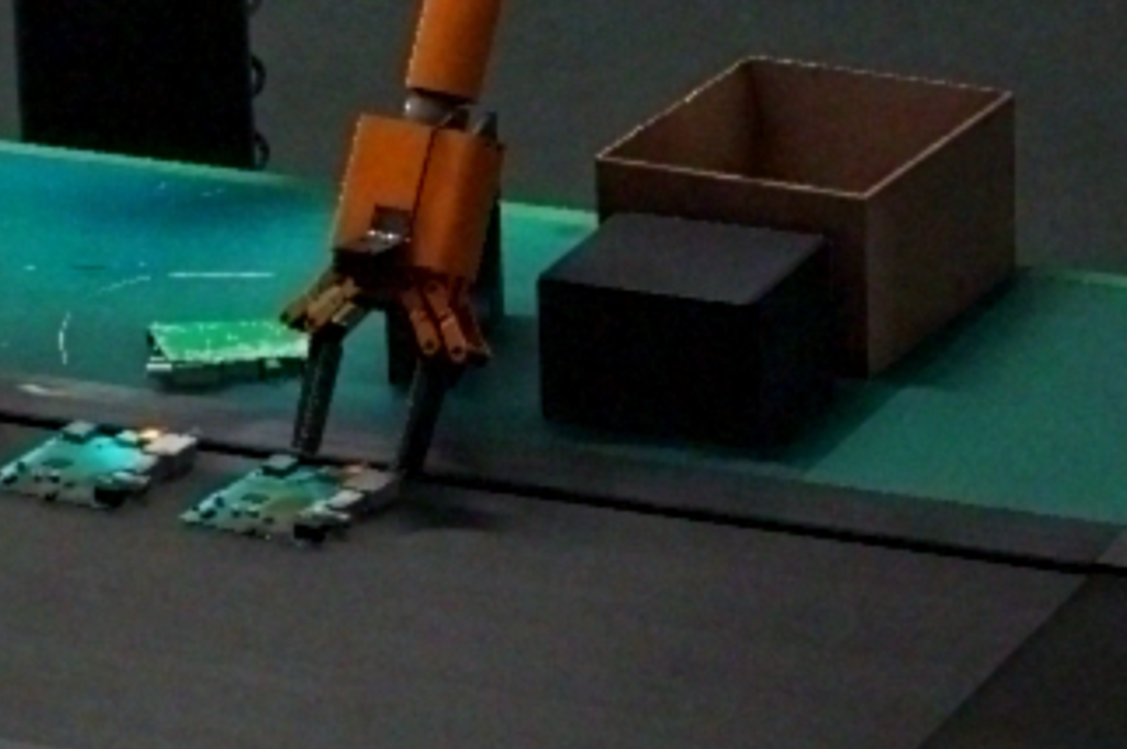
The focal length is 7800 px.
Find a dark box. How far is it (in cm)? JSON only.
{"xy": [708, 355], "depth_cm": 450.4}
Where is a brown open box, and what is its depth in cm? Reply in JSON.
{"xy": [925, 162], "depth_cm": 461.8}
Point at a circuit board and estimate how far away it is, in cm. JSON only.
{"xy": [327, 491], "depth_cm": 451.2}
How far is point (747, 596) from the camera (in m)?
4.336
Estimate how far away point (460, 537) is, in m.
4.443
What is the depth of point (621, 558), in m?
4.399
